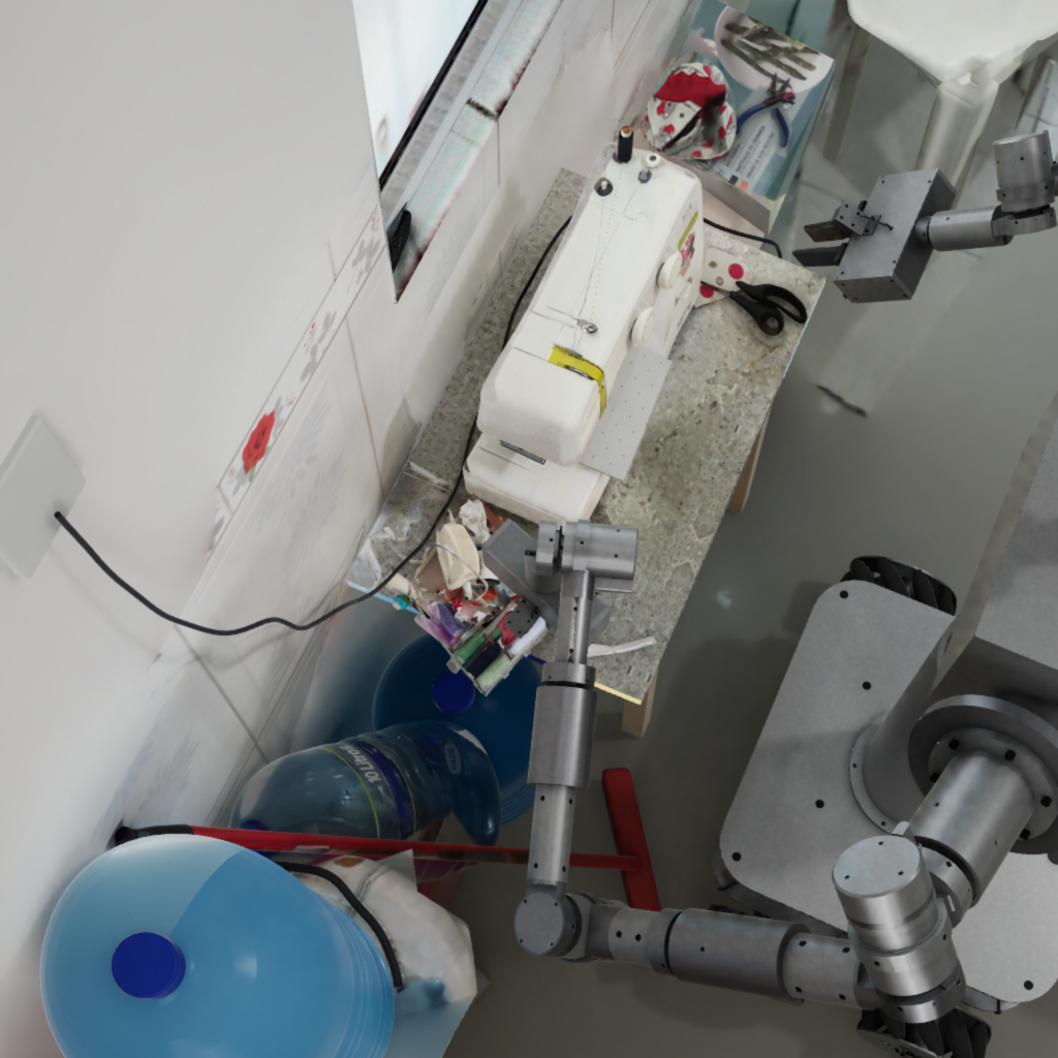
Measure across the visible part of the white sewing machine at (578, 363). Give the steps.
Physical size: about 44.6 cm
Edge pixels: (508, 510), (675, 164)
Apparent size = sqrt((675 - 508)^2 + (510 - 164)^2) = 384 px
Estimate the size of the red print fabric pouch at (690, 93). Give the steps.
Physical size: about 16.2 cm
Edge pixels: (690, 52), (690, 158)
Apparent size = 158 - 52 = 106 px
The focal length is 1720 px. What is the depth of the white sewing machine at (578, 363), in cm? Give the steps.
Distance from the camera = focal length * physical size / apparent size = 1720 * 44.6 / 384 = 199.8 cm
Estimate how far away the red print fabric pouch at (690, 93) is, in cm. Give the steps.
Distance from the camera = focal length * physical size / apparent size = 1720 * 16.2 / 106 = 262.9 cm
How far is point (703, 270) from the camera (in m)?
2.209
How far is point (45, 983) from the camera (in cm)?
148.6
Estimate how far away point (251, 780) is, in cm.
205.2
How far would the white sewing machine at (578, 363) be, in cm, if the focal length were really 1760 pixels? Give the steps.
Distance from the camera = focal length * physical size / apparent size = 1760 * 44.6 / 384 = 204.4 cm
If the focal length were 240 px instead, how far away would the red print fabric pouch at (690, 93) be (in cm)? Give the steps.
Distance from the camera = focal length * physical size / apparent size = 240 * 16.2 / 106 = 36.7 cm
